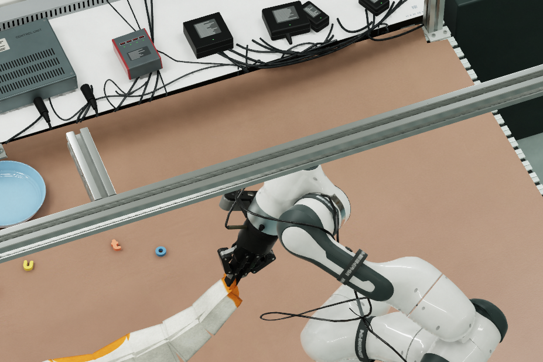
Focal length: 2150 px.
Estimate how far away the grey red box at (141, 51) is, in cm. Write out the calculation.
True size ≈ 10.1 cm
Edge pixels: (118, 60), (155, 47)
Size in pixels = √((155 − 118)² + (60 − 47)²) = 39 px
Distance from the camera = focal length × true size / size in pixels = 2150 × 10.1 / 39 = 556.8 cm
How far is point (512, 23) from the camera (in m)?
5.806
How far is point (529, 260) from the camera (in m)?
5.043
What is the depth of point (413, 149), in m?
5.243
